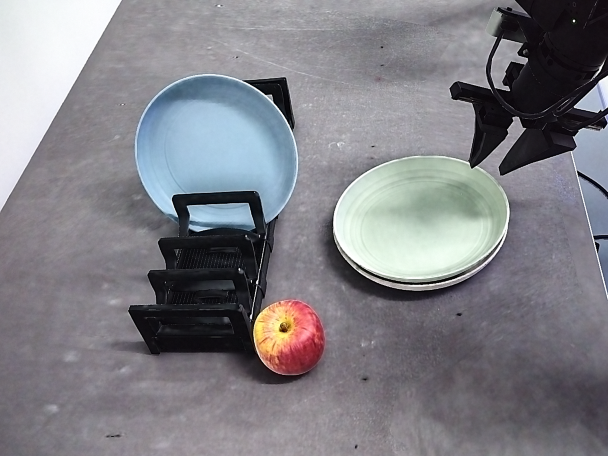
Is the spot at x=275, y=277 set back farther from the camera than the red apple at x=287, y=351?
yes

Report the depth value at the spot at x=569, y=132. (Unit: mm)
approx. 670mm

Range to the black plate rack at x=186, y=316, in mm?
approx. 679mm

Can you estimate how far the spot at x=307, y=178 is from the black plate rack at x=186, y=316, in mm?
approx. 293mm

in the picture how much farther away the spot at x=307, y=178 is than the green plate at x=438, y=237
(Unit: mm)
approx. 131mm

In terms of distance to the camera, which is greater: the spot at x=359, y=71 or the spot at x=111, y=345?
the spot at x=359, y=71

